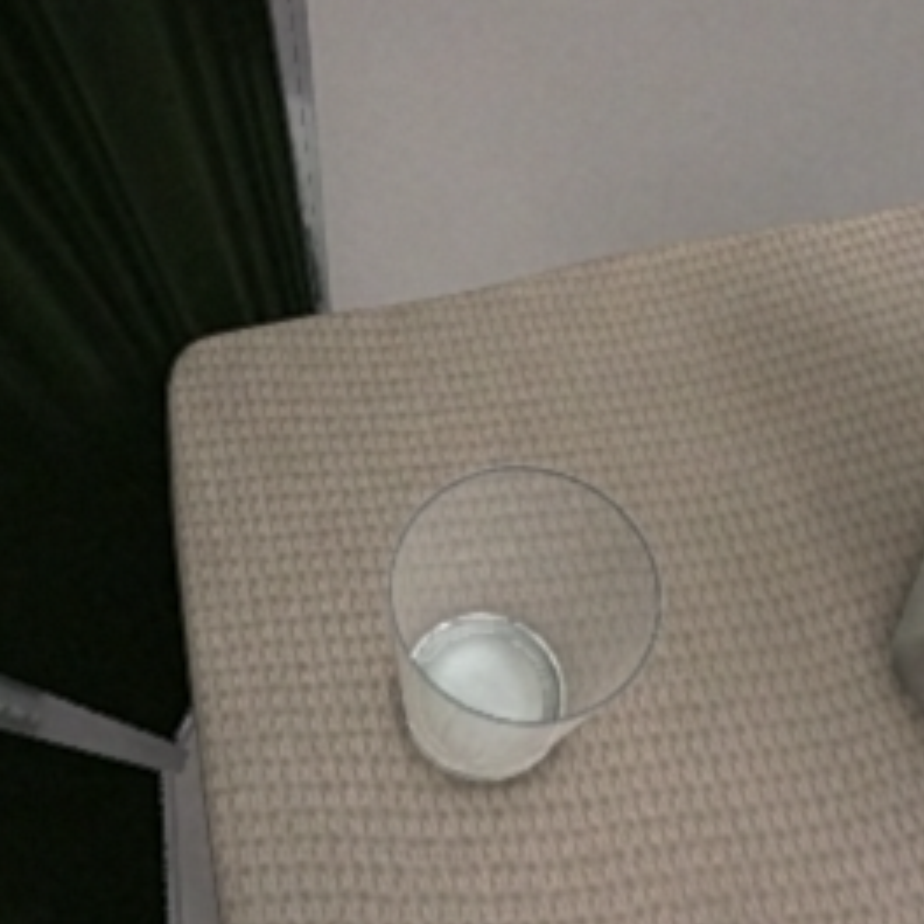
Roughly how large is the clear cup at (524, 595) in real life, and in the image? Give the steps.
Physical size ≈ 9.2 cm
Edge pixels: (399, 693), (629, 513)
Size in the image = √((629 − 399)² + (693 − 513)²) = 292 px
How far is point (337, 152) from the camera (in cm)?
137.4
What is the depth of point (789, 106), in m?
1.39
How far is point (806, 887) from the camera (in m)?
0.30
